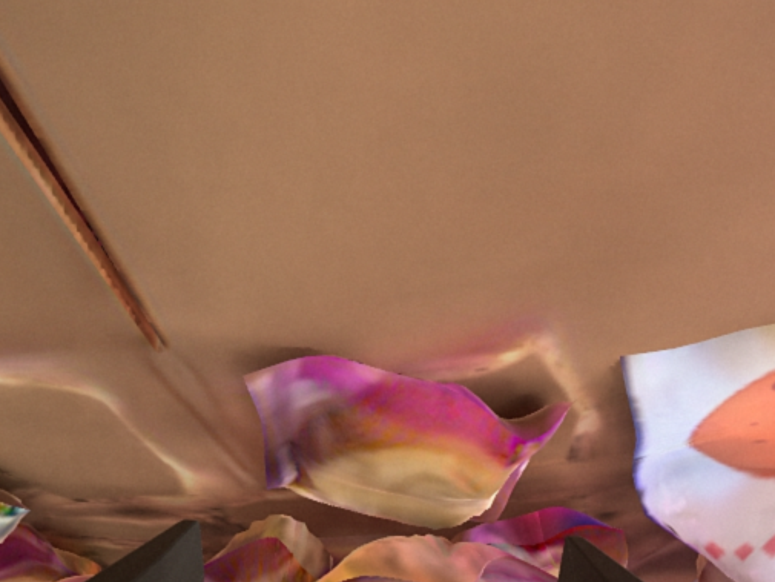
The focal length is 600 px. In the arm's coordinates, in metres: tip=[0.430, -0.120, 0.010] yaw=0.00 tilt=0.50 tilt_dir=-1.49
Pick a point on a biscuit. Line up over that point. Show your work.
Biscuit: pixel (349, 449)
Going straight down, the gripper lands at: (379, 488)
Gap right in the picture ≈ -0.005 m
Gap up in the picture ≈ 0.012 m
Picture right, in the arm's axes = (cos(yaw), sin(yaw)) = (cos(0.00), sin(0.00)) = (1.000, 0.000)
Picture up, in the arm's axes = (-sin(yaw), cos(yaw)) = (0.000, 1.000)
Move = gap right * picture right + gap up * picture up = -0.005 * (1.000, 0.000) + 0.012 * (0.000, 1.000) = (-0.005, 0.012) m
New position = tip + move = (0.430, -0.120) + (-0.005, 0.012) = (0.425, -0.108) m
Length of the move = sqrt((-0.005)^2 + 0.012^2) = 0.013 m
Lined up before the move (within 0.02 m)? 0.013 < 0.02, so yes
